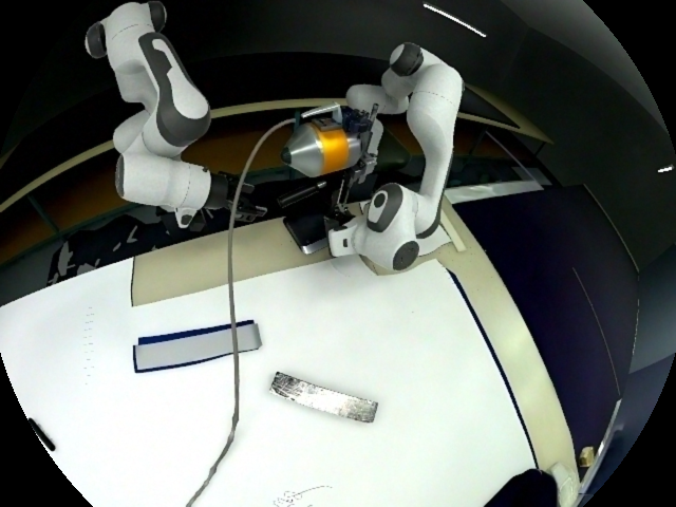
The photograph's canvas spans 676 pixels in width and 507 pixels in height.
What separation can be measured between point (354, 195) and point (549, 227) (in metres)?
1.36

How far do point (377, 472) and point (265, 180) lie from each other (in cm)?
220.6

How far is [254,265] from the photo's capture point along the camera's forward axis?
0.71 m

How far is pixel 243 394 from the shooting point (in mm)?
502

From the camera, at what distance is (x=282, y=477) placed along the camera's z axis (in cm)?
39.8

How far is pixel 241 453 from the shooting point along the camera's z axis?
1.360ft

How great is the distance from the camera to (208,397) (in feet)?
1.56

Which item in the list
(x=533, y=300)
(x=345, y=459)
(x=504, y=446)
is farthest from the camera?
(x=533, y=300)

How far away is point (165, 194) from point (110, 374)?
585 mm

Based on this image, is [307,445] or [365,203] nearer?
[307,445]

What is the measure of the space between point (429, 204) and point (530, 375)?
799 mm

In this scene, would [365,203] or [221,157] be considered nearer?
[365,203]

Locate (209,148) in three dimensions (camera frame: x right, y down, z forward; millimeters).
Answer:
(-1229, -1007, 1951)

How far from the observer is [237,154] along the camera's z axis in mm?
1944

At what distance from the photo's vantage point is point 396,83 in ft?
2.00

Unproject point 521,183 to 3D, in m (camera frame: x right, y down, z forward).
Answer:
(1.389, -0.532, 1.420)

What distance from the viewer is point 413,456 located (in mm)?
468
